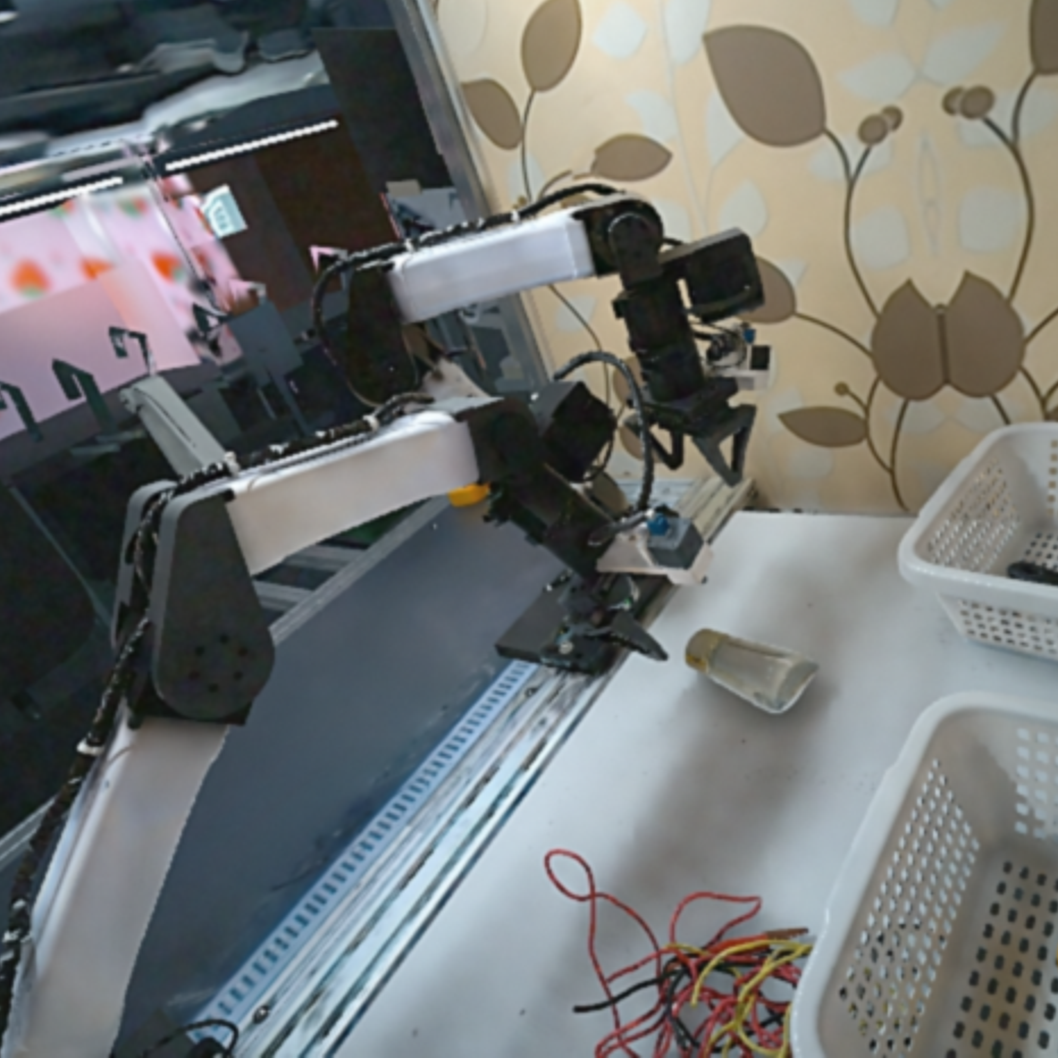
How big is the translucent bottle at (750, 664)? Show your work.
Real size: about 8.9 cm
Edge pixels: (713, 646), (801, 690)
Size in pixels = sqrt((801 - 713)^2 + (690 - 646)^2) = 98 px
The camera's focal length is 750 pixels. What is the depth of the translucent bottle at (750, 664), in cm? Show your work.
Distance from the camera = focal length * real size / size in pixels = 750 * 8.9 / 98 = 68.1 cm
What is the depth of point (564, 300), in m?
1.049
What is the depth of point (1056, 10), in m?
0.615
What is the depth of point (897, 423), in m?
0.880
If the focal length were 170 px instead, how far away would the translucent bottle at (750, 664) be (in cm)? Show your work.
Distance from the camera = focal length * real size / size in pixels = 170 * 8.9 / 98 = 15.4 cm
